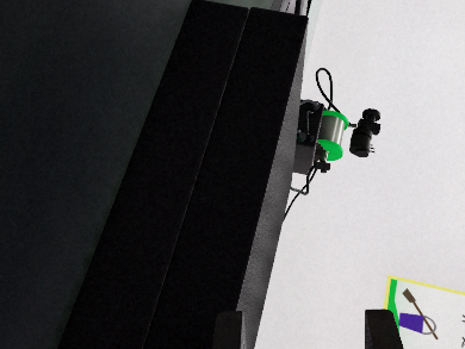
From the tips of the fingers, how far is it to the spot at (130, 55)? The Euclidean distance from the gripper fingertips to the spot at (130, 55) is 5.3 inches.
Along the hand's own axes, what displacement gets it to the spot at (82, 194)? Getting the fingertips onto the spot at (82, 194) requires moving 3.2 inches to the left, 0.7 inches up and 2.3 inches forward.
